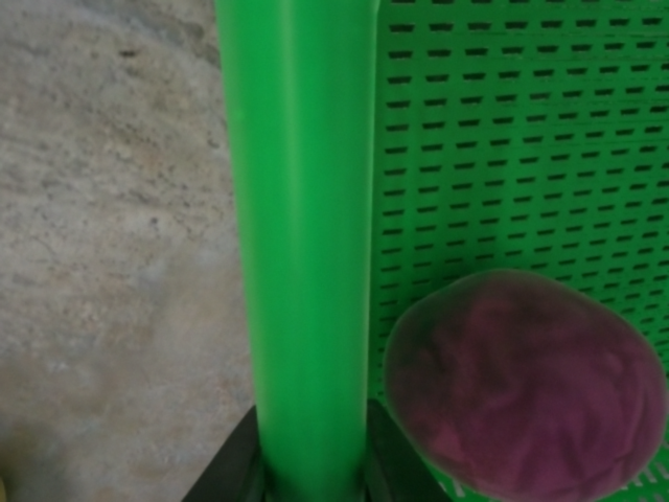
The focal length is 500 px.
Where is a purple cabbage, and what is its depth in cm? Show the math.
Position in the image: (488, 350)
Edge pixels: (474, 491), (575, 289)
Apparent span = sqrt((575 - 474)^2 + (491 - 289)^2) = 226 px
True span ≈ 6.1 cm
Depth = focal length * true span / apparent span = 500 * 6.1 / 226 = 13.5 cm
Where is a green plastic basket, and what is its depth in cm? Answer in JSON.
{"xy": [321, 304], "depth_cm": 5.5}
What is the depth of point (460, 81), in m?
0.149
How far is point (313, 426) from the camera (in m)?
0.062
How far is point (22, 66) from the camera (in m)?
0.130
